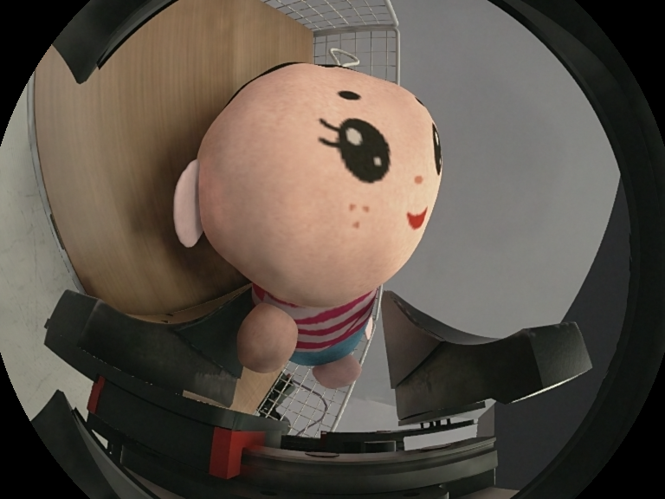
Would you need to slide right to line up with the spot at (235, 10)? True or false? False.
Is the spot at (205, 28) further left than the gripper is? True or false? True.
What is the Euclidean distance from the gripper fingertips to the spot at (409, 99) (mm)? Approx. 109mm.
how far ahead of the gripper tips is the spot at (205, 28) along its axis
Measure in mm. Approx. 36mm.
